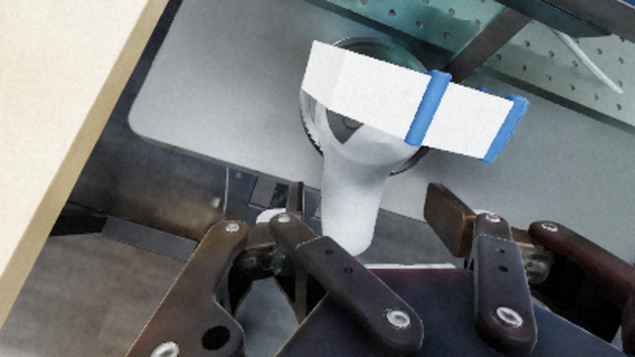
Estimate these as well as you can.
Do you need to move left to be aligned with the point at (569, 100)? no
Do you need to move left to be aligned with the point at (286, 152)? yes
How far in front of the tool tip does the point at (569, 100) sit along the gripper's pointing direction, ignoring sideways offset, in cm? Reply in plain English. Roughly 10.9 cm ahead of the tips.
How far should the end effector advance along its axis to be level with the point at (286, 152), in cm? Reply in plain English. About 5.8 cm, forward only.
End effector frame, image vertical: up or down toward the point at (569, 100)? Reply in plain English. Move up in the image.
